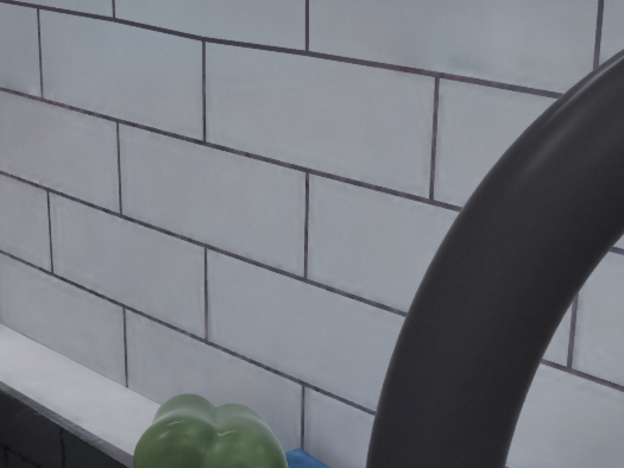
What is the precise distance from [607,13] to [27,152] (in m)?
0.277

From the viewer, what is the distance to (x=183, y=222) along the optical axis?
0.422 metres

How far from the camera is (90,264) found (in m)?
0.470

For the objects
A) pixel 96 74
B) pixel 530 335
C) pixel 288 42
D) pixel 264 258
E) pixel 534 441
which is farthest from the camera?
pixel 96 74

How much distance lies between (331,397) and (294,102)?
0.099 m

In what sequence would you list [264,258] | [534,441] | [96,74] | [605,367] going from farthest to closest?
1. [96,74]
2. [264,258]
3. [534,441]
4. [605,367]

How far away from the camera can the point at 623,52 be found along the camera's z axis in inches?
6.47

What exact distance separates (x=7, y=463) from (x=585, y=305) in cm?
21.0

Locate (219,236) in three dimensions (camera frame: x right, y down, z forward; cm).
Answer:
(-3.3, 0.1, 41.0)

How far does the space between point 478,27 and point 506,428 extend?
6.79 inches

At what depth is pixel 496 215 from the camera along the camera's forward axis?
0.521ft

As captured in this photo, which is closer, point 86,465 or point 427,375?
point 427,375

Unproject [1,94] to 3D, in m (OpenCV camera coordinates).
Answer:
(-0.131, -0.059, 0.490)

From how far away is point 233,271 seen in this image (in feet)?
1.339

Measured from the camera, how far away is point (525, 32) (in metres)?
0.304

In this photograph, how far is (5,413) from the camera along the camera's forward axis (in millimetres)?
438

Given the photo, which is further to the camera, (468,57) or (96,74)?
(96,74)

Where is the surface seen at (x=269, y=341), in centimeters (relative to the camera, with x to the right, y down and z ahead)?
(-1.5, 3.7, 40.3)

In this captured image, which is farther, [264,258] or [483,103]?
[264,258]

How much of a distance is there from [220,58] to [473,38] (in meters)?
0.104

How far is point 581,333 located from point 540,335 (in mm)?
157

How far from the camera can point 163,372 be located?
451mm

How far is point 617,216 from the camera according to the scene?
158 mm
